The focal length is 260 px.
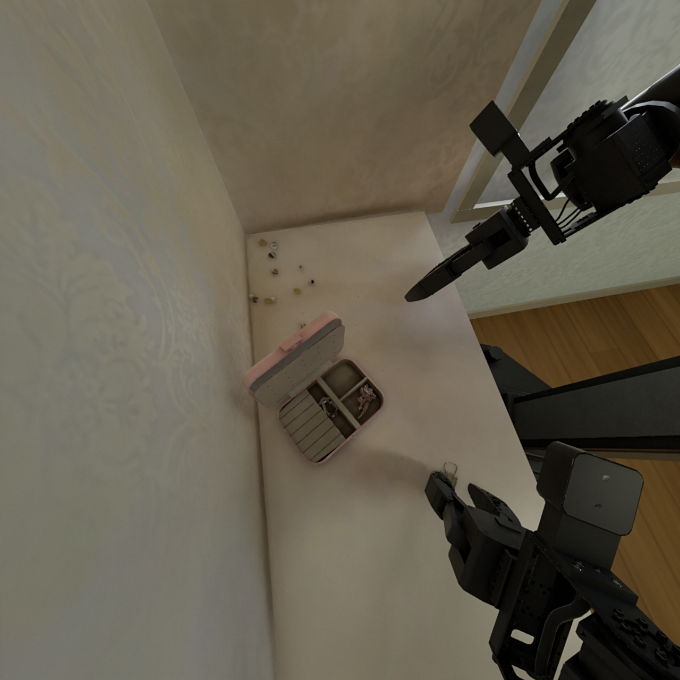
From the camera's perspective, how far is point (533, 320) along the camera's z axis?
1349mm

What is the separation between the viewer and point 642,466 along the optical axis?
109.9cm

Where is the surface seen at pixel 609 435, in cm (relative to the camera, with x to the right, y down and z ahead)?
(51.1, 18.1, 49.2)

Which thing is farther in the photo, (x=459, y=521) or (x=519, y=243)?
(x=519, y=243)

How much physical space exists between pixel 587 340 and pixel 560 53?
1384mm

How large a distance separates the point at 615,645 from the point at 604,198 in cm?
35.8

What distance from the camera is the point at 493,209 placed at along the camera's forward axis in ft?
2.099

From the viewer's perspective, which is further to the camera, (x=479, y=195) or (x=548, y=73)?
(x=479, y=195)

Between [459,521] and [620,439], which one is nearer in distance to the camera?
[459,521]

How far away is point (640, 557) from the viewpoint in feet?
3.223

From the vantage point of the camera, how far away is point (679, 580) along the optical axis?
3.141 ft

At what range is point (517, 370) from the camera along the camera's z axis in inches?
37.24

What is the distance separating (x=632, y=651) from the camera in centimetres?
12.8

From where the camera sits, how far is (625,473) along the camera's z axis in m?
0.180

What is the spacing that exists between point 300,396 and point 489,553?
0.294m

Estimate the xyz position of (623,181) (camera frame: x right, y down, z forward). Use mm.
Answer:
(274, -153, 251)

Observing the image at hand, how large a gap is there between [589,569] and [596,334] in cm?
163.7

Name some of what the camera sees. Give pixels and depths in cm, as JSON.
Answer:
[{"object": "pink jewelry box", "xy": [309, 380], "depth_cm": 42.8}]
